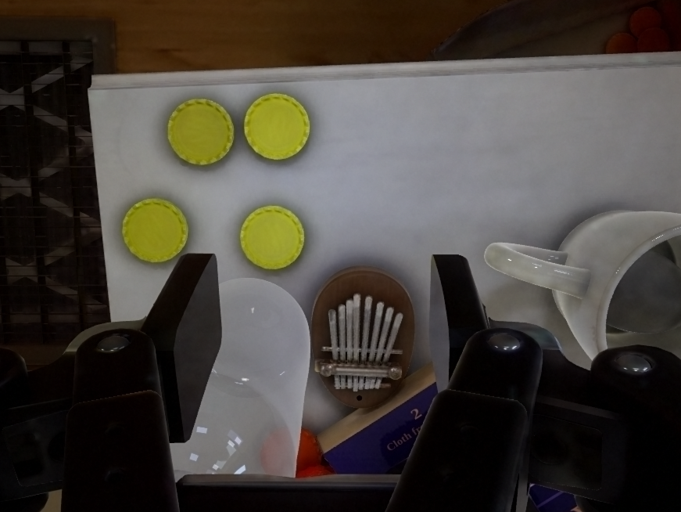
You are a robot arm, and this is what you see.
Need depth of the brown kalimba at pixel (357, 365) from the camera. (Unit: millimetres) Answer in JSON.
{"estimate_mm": 379}
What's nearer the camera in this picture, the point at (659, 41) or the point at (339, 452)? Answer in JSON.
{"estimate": "point at (339, 452)"}
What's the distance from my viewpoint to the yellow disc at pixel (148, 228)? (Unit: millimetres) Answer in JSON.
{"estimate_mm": 387}
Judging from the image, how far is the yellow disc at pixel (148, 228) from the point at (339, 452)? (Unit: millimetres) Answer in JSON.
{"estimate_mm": 147}
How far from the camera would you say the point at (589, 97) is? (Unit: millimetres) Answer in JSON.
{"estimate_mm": 378}
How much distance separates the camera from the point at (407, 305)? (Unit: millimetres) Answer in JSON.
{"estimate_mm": 381}
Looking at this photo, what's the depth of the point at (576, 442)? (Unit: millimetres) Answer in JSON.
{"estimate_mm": 113}
